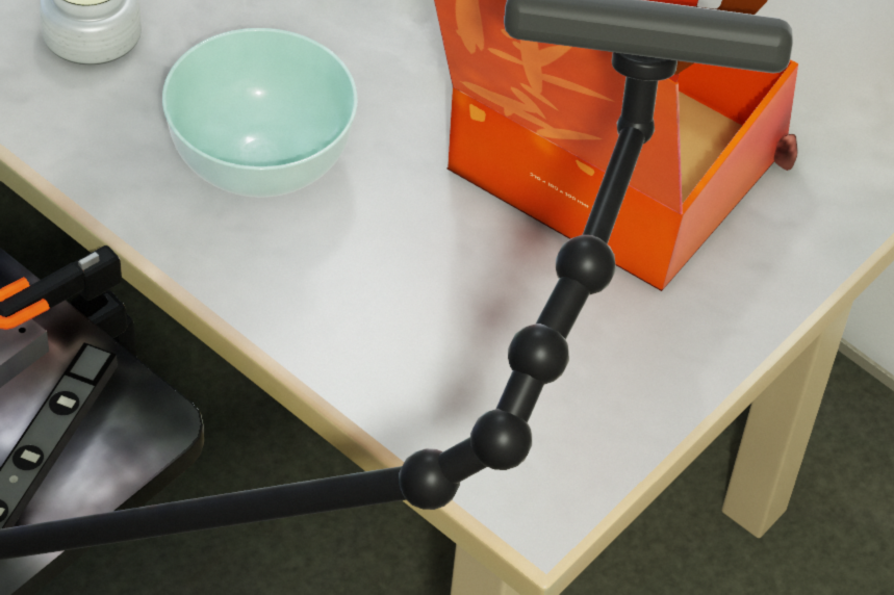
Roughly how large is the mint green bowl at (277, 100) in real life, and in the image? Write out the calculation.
Real size ≈ 14.8 cm
Opposite edges: (164, 112), (355, 112)
Apparent size = 355 - 164 = 191 px
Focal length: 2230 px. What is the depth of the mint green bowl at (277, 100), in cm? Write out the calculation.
Distance from the camera = focal length × real size / apparent size = 2230 × 14.8 / 191 = 172.8 cm
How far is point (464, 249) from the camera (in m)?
1.768
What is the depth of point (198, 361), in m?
2.578
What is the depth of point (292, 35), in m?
1.792
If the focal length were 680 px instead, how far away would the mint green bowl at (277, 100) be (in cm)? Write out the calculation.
Distance from the camera = focal length × real size / apparent size = 680 × 14.8 / 191 = 52.7 cm
